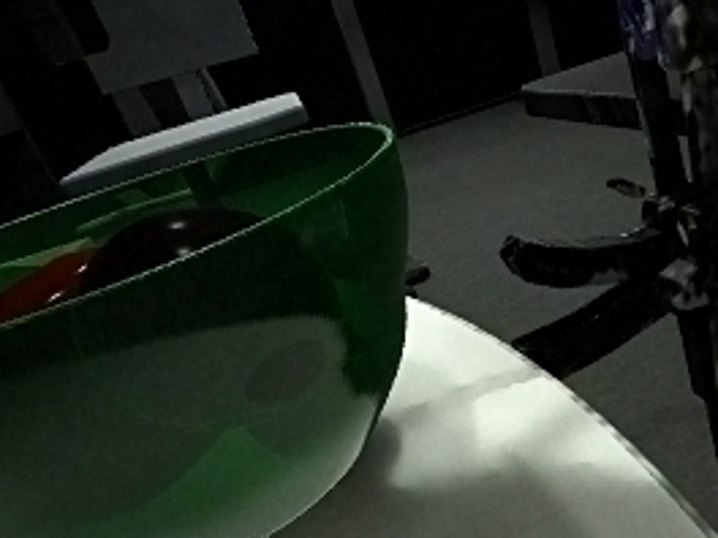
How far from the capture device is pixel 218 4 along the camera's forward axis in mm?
1799

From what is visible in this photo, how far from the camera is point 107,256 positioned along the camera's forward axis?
5.79 inches

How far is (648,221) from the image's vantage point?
0.277 meters

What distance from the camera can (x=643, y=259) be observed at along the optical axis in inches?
10.53

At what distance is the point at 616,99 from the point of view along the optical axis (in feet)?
1.039

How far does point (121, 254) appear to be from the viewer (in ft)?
0.475

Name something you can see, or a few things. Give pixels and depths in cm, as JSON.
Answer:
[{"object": "green bowl", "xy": [251, 427], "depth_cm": 14.3}]

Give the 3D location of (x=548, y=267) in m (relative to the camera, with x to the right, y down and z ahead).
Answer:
(0.080, 0.000, 0.259)

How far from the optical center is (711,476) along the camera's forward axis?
1.031 m

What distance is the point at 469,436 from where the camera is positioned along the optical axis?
189 millimetres

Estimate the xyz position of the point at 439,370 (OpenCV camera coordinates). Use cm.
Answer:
(3.2, 3.6, 23.1)
